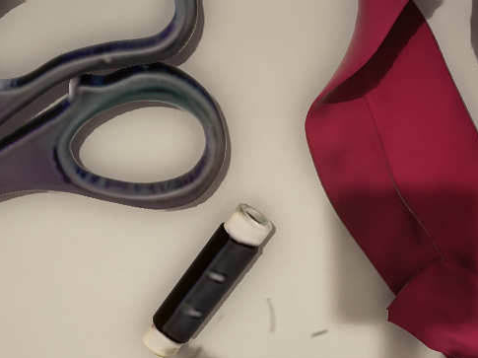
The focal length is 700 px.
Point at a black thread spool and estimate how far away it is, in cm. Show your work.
Position in the image: (170, 332)
Edge pixels: (153, 353), (259, 211)
Apparent size = √((259 - 153)² + (353 - 211)²) = 177 px
Real size ≈ 6.2 cm
Distance from the camera = focal length · real size / apparent size = 700 · 6.2 / 177 = 24.5 cm
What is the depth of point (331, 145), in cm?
21.8
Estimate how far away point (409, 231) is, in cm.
23.7
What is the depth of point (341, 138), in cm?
21.8
